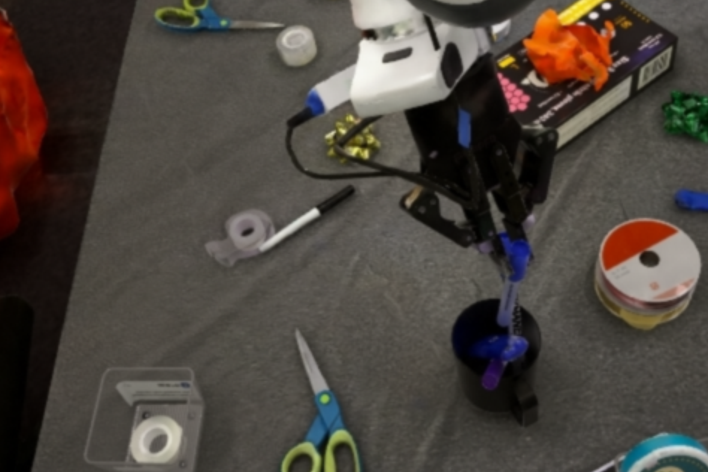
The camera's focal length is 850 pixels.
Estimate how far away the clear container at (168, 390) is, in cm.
86.5
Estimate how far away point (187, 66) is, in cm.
123.1
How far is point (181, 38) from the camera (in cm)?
126.8
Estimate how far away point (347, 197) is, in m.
1.046
